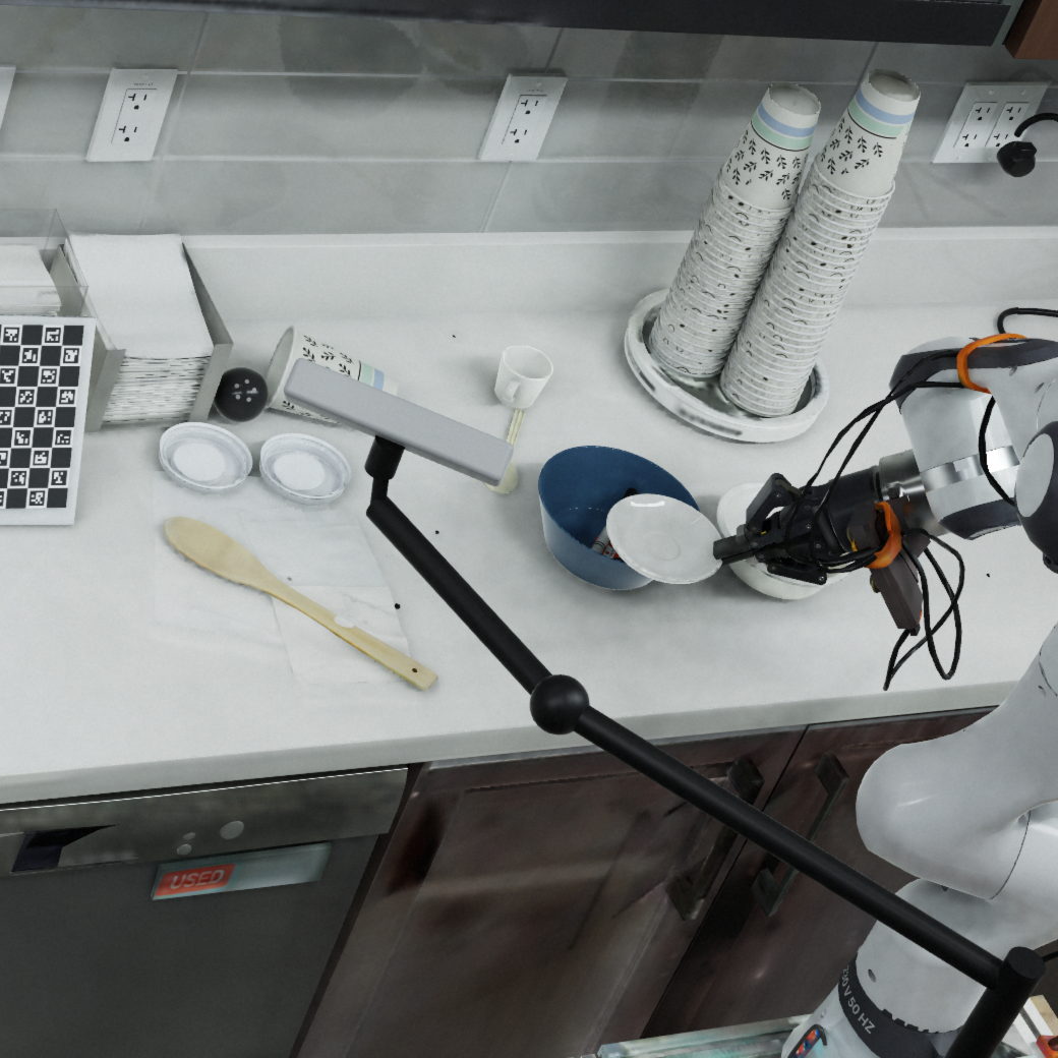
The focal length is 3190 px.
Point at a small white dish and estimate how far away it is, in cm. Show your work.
Position in the image: (649, 521)
Opposite edges: (609, 511), (720, 567)
Size in the image = √((720 − 609)² + (567 − 511)²) = 124 px
True size ≈ 12.0 cm
Distance from the camera = focal length × true size / size in the image = 3190 × 12.0 / 124 = 308.7 cm
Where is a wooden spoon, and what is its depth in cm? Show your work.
Position in the image: (202, 541)
Opposite edges: (164, 522), (437, 678)
Size in the image = √((437 − 164)² + (678 − 522)²) = 314 px
True size ≈ 30.5 cm
Distance from the camera = focal length × true size / size in the image = 3190 × 30.5 / 314 = 309.9 cm
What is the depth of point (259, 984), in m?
3.147
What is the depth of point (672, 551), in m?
3.117
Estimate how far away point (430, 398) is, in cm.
336.1
